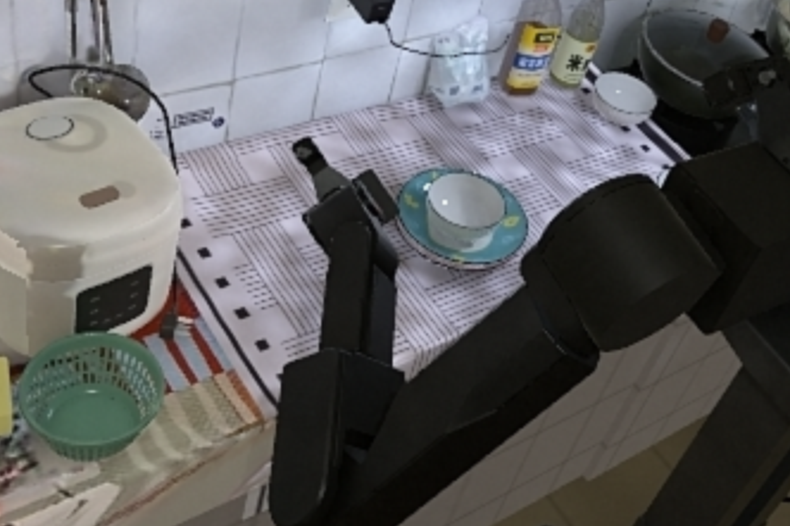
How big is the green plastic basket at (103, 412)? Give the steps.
True size: about 15.1 cm
Edge pixels: (42, 440), (139, 343)
Size in pixels = sqrt((139 - 42)^2 + (440 - 343)^2) = 137 px
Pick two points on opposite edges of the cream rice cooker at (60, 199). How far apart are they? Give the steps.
True size: about 28.0 cm
Edge pixels: (36, 102), (93, 330)
Size in pixels = sqrt((93 - 36)^2 + (330 - 102)^2) = 235 px
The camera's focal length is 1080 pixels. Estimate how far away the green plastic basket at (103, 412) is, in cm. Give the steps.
Distance = focal length * true size / size in pixels = 1080 * 15.1 / 137 = 119.0 cm
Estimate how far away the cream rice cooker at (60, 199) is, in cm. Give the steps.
Distance = focal length * true size / size in pixels = 1080 * 28.0 / 235 = 128.7 cm
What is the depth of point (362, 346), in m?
1.078
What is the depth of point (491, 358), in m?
0.931
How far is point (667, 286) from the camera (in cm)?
86.9
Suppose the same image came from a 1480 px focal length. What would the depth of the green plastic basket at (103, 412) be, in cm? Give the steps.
Distance = focal length * true size / size in pixels = 1480 * 15.1 / 137 = 163.1 cm
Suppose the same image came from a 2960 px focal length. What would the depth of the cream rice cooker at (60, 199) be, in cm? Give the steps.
Distance = focal length * true size / size in pixels = 2960 * 28.0 / 235 = 352.7 cm
